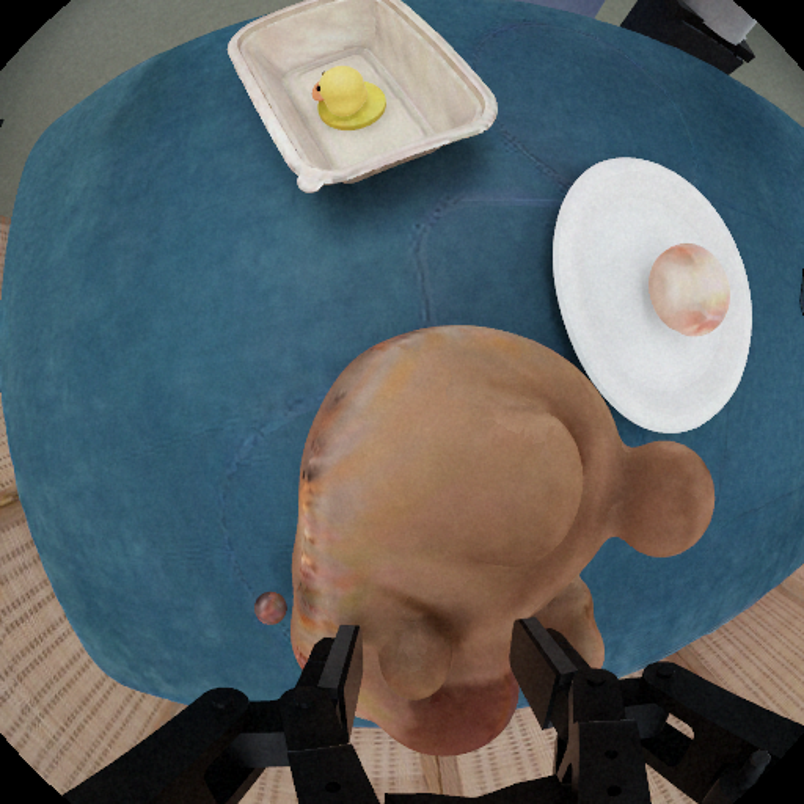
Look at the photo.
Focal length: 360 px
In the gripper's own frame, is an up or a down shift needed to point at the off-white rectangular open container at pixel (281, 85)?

up

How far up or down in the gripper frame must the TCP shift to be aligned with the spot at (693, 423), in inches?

up by 3.0

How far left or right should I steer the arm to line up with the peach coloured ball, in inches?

right by 6.4

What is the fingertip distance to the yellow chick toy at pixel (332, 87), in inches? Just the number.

11.4

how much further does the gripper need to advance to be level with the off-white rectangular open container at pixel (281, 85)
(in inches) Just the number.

2.4

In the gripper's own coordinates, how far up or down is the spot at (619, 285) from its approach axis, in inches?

up by 6.9

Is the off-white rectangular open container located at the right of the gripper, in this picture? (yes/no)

No

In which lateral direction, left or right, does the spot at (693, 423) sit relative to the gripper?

right

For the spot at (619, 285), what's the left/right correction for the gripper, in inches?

right by 5.5

